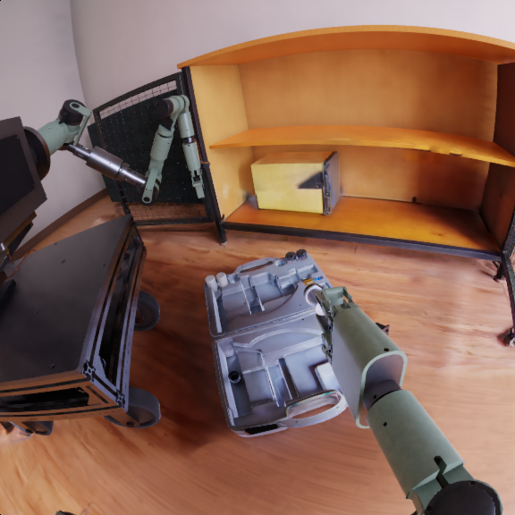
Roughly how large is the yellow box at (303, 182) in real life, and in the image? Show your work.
Physical size: about 37.3 cm
Edge pixels: (253, 182), (339, 182)
Apparent size = 339 - 253 = 86 px
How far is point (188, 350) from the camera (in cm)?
72.7
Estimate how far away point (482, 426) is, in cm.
41.7
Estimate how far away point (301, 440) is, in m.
0.49
